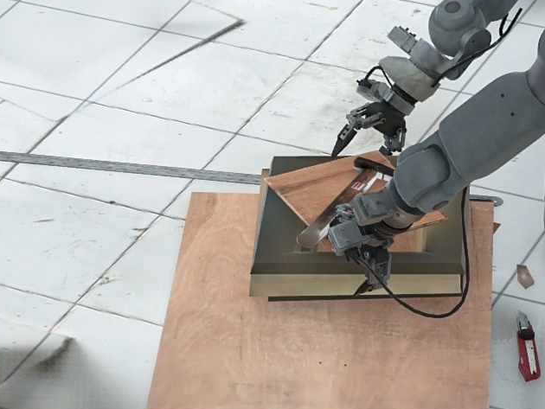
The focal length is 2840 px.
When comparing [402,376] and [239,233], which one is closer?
[402,376]

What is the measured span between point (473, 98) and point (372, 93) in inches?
23.92

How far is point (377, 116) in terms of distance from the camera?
15.344ft

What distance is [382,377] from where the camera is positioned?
14.195 feet

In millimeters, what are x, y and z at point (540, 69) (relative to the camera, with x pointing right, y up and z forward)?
(381, 192, 4043)

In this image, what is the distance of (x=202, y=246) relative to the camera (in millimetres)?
4655

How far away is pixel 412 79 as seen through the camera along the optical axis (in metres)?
4.675

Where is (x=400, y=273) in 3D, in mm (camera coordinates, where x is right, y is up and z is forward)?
(200, -108, 4430)

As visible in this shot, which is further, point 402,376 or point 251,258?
point 251,258

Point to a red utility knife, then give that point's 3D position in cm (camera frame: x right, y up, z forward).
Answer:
[527,341], at (39.3, -21.1, 439.1)

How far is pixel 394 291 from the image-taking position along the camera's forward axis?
4.441m

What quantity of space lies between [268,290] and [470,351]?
0.330 metres

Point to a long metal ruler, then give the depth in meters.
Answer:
(125, 169), 4.877 meters

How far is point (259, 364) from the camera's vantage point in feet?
14.299

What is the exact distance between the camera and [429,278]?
4.438 metres

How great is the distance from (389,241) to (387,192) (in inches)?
4.19

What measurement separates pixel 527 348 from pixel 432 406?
8.09 inches

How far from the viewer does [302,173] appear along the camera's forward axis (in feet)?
15.334
